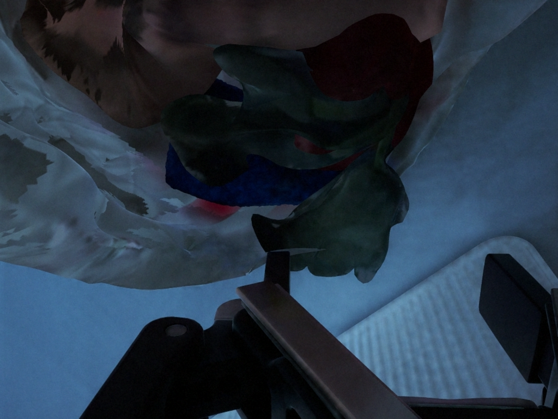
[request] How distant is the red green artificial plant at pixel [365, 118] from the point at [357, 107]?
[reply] about 0.5 cm
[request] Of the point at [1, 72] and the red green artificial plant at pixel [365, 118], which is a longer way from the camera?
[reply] the point at [1, 72]
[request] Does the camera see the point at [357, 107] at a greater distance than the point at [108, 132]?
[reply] no
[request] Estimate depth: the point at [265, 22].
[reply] about 18.9 cm
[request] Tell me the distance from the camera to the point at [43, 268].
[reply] about 18.4 cm
